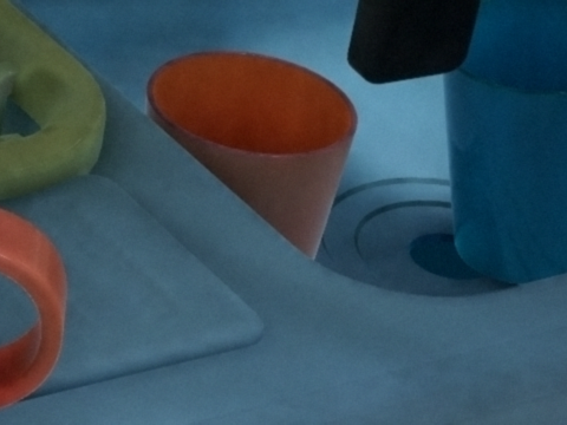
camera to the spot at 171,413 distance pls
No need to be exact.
0.39 m
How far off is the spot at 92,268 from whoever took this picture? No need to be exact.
0.42 m
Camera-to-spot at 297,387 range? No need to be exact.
0.40 m
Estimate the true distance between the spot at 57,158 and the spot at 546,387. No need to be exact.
0.09 m
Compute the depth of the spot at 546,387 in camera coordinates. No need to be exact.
0.42 m
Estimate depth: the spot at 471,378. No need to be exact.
0.41 m
